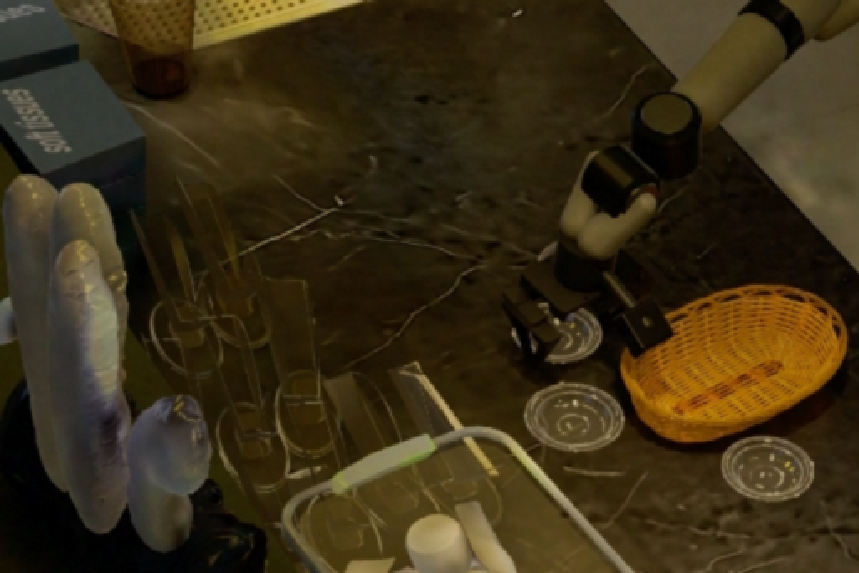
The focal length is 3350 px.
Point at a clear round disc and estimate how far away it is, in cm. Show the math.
Pixel: (590, 419)
Edge pixels: (524, 413), (622, 422)
Size in the image = sqrt((622 - 524)^2 + (422 - 413)^2) = 98 px
Real size: about 9.2 cm
Depth = focal length * real size / size in the image = 3350 * 9.2 / 98 = 314.5 cm
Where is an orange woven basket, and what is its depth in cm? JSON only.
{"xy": [675, 429], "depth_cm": 308.5}
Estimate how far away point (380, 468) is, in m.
2.81
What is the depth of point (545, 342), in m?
3.09
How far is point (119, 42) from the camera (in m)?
3.51
